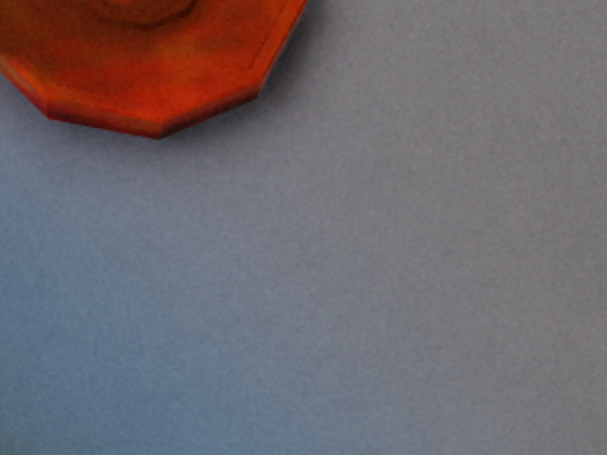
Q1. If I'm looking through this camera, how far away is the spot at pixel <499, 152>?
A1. 25.6 cm

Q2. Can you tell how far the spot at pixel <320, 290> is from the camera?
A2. 24.1 cm

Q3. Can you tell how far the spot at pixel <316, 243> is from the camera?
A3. 24.4 cm

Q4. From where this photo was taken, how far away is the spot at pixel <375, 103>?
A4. 25.5 cm

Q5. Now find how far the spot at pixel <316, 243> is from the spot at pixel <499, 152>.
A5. 4.0 cm

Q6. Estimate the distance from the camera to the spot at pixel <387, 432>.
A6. 23.4 cm

